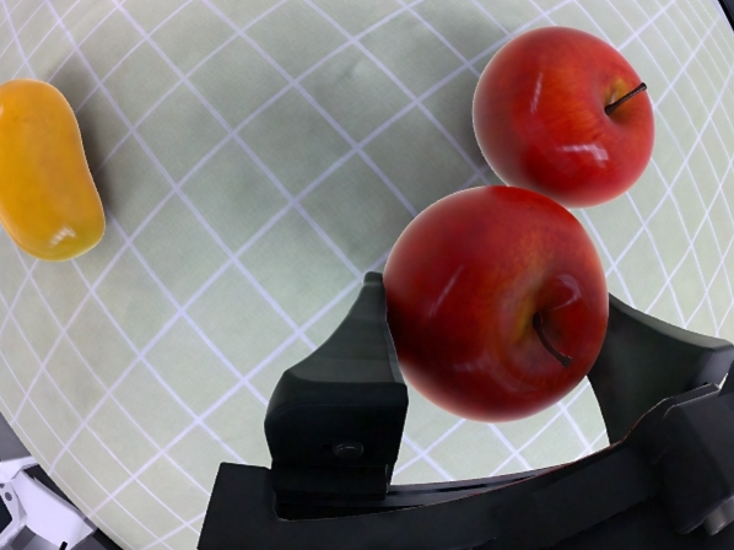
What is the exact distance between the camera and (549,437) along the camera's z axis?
179mm

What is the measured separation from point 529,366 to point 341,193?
11.2 centimetres

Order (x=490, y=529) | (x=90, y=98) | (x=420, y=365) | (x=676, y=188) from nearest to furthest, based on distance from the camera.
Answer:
(x=490, y=529), (x=420, y=365), (x=90, y=98), (x=676, y=188)

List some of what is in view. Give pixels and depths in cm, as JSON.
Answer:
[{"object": "red apple", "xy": [467, 284], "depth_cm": 8.2}]

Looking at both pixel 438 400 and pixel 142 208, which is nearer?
pixel 438 400

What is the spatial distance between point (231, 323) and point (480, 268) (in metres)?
0.12

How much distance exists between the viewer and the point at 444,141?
16.0 centimetres

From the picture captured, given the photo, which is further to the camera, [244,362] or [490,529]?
[244,362]

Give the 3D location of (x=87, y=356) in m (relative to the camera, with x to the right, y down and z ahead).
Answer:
(-0.164, 0.048, 0.155)

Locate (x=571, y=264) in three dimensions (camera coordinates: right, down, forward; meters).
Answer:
(0.054, -0.003, 0.082)

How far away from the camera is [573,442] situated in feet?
0.60

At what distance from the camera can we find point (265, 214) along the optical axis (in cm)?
15.7

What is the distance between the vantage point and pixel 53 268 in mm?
149

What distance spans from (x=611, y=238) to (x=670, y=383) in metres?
0.13

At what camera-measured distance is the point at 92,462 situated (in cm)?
16.0

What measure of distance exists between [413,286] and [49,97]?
18.9 cm

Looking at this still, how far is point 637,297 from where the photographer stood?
0.18m

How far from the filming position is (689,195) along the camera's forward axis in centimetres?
17.5
